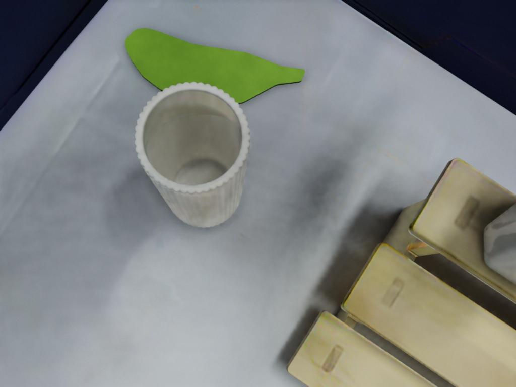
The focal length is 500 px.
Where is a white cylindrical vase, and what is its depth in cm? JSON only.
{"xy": [197, 164], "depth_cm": 52.5}
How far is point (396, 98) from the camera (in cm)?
56.0
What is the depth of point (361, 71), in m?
0.56
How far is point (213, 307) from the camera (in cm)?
50.8
